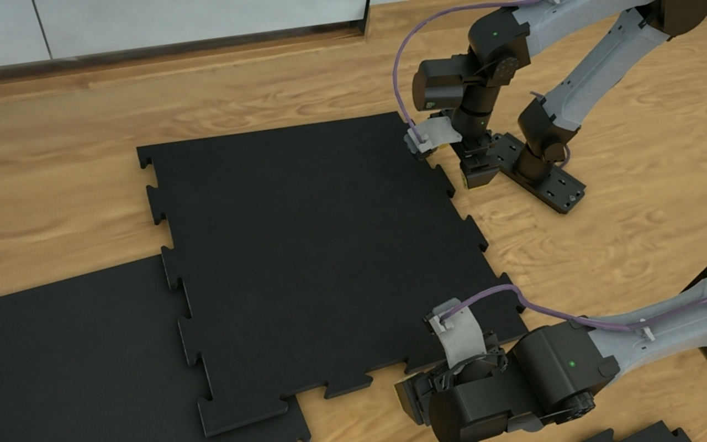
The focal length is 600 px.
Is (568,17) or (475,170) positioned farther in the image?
(475,170)

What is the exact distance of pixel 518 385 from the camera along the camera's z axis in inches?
23.92

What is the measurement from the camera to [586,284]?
975 millimetres

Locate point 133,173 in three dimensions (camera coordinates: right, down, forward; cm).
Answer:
(-36.2, -7.9, 99.0)

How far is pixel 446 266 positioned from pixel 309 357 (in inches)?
10.58

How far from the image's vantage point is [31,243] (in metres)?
0.885

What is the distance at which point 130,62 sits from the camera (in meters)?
1.152

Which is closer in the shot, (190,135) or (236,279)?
(236,279)

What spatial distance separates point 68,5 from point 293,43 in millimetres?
428

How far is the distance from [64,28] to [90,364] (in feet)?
1.963

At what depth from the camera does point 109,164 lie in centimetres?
99.4

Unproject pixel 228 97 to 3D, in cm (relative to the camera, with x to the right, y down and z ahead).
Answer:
(-23.4, -23.2, 112.9)

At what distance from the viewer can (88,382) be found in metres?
0.756

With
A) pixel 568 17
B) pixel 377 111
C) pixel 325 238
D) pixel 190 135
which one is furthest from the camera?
pixel 377 111

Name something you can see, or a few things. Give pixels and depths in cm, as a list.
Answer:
- black floor tile [323,209]: 96.4 cm

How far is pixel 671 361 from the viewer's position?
0.908 metres

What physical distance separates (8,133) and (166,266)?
40.9 centimetres

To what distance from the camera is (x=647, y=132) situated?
1.229 metres
